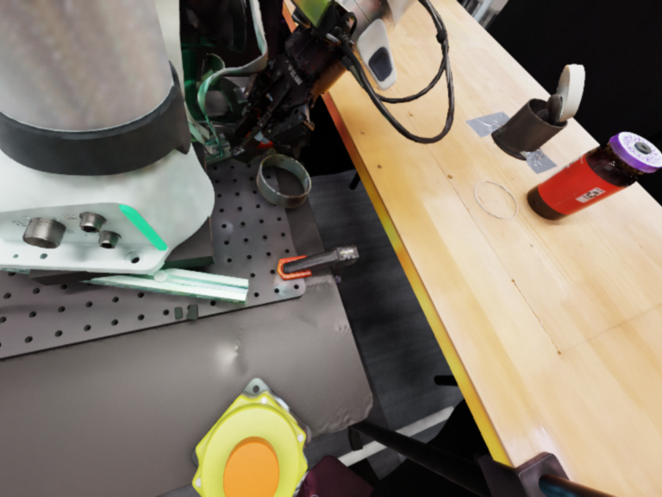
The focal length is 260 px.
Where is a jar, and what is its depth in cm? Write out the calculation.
Pixel: (579, 182)
Opposite edges: (572, 161), (594, 203)
Size in the image = sqrt((594 - 572)^2 + (203 - 161)^2) = 47 px
True size ≈ 7.2 cm
Depth = focal length * true size / size in the image = 260 * 7.2 / 47 = 39.8 cm
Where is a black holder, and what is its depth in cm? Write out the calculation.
Pixel: (531, 140)
Opposite edges: (515, 114), (542, 144)
Size in the image = sqrt((542 - 515)^2 + (144 - 114)^2) = 40 px
True size ≈ 7.7 cm
Depth = focal length * true size / size in the image = 260 * 7.7 / 40 = 50.0 cm
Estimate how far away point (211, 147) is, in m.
0.368
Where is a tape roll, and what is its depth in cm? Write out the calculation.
Pixel: (288, 201)
Opposite edges: (259, 168), (307, 194)
Size in the image = sqrt((307 - 259)^2 + (194 - 168)^2) = 55 px
True size ≈ 7.8 cm
Depth = focal length * true size / size in the image = 260 * 7.8 / 55 = 36.9 cm
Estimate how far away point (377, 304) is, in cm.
125.5
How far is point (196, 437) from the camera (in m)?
0.255
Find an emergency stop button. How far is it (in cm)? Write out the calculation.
Pixel: (258, 451)
Opposite edges: (214, 423), (294, 491)
Size in the image = sqrt((294 - 214)^2 + (491 - 423)^2) = 105 px
True size ≈ 8.1 cm
Depth = focal length * true size / size in the image = 260 * 8.1 / 105 = 20.1 cm
